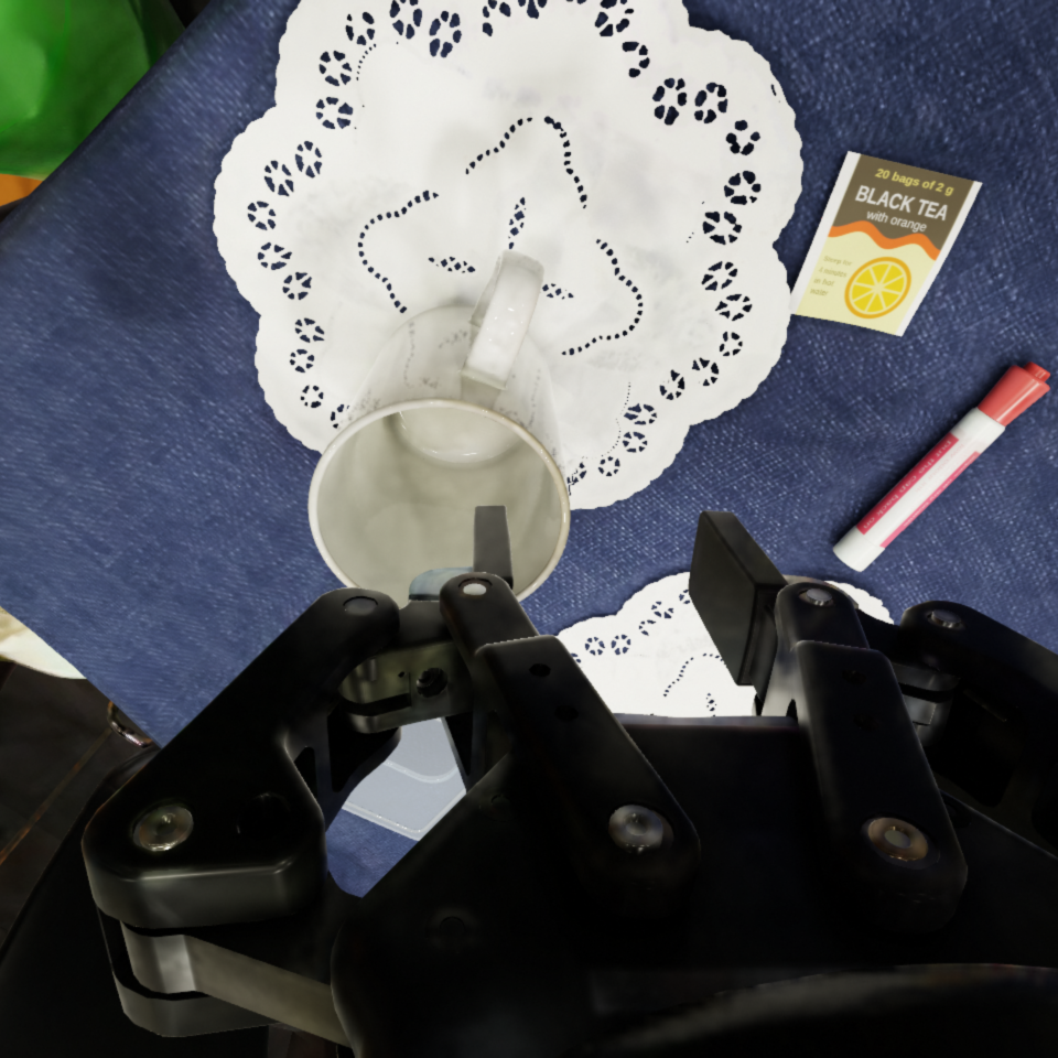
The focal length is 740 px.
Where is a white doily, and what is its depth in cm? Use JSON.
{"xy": [508, 79], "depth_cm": 28.6}
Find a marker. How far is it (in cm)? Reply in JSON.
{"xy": [974, 442], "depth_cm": 34.1}
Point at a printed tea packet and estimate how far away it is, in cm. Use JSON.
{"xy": [922, 214], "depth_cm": 30.3}
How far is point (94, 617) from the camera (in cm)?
45.3
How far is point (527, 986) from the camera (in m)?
0.06
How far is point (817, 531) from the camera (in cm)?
39.2
